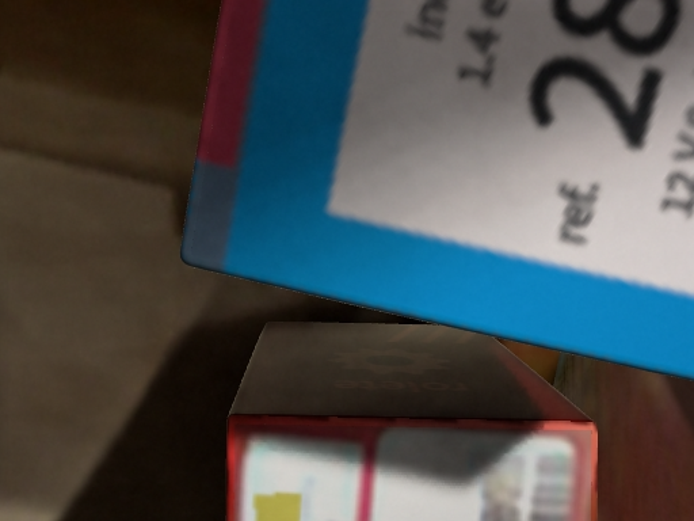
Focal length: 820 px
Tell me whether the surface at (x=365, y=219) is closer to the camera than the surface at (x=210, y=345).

Yes

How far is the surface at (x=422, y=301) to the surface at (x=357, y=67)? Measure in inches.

0.9

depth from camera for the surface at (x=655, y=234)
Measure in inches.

3.0

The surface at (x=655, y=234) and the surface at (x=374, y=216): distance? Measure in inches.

1.0

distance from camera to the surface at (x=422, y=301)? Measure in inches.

3.0

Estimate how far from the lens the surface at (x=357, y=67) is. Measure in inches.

2.9

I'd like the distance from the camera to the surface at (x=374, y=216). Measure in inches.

3.0

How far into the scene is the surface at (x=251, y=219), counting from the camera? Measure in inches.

3.0

